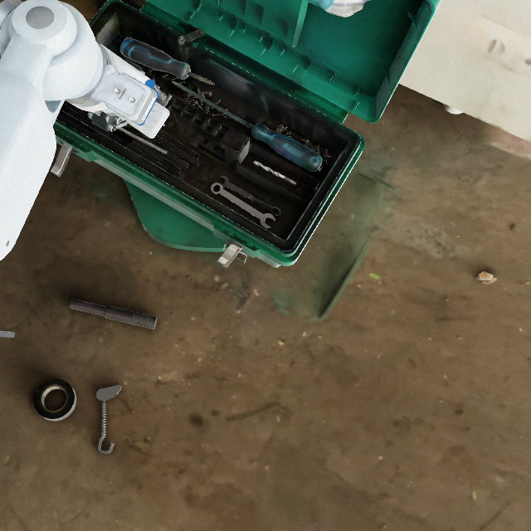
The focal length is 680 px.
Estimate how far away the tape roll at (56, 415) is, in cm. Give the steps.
Real size ≈ 5.7 cm
Opposite edges: (40, 414), (70, 385)
Apparent size = √((70 - 40)² + (414 - 385)²) = 42 px
Depth = focal length · real size / apparent size = 680 · 5.7 / 42 = 92.3 cm
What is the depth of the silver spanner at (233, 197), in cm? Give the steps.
Real size ≈ 9.5 cm
Opposite edges: (212, 184), (265, 219)
Apparent size = √((265 - 212)² + (219 - 184)²) = 64 px
Depth = focal length · real size / apparent size = 680 · 9.5 / 64 = 100.9 cm
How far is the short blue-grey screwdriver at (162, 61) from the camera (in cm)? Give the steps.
Real size ≈ 15.3 cm
Opposite edges: (121, 44), (213, 83)
Apparent size = √((213 - 121)² + (83 - 44)²) = 100 px
Depth = focal length · real size / apparent size = 680 · 15.3 / 100 = 104.0 cm
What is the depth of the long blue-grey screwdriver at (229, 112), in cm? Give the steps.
Real size ≈ 25.7 cm
Opposite edges: (176, 82), (320, 166)
Apparent size = √((320 - 176)² + (166 - 82)²) = 167 px
Depth = focal length · real size / apparent size = 680 · 25.7 / 167 = 104.6 cm
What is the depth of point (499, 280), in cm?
106.9
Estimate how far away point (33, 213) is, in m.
1.095
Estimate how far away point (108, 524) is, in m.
0.930
